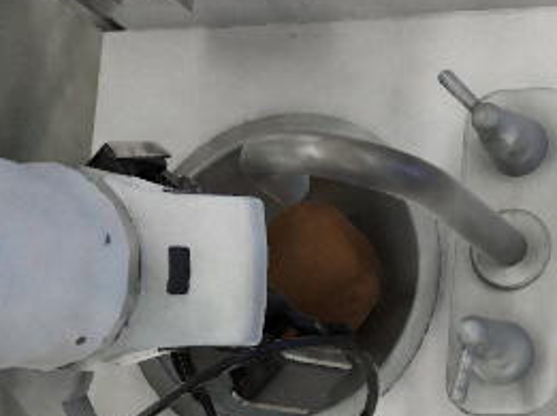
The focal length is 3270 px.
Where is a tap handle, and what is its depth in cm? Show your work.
Position in the image: (508, 139)
Edge pixels: (442, 70), (537, 166)
Apparent span = sqrt((537 - 442)^2 + (166 - 70)^2) = 135 px
True span: about 6.4 cm
Distance = focal length * true span / apparent span = 3270 * 6.4 / 135 = 155.0 cm
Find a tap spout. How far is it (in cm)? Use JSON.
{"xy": [297, 156], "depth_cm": 140.2}
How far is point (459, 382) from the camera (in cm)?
146.5
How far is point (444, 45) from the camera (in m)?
1.572
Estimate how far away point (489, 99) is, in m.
1.539
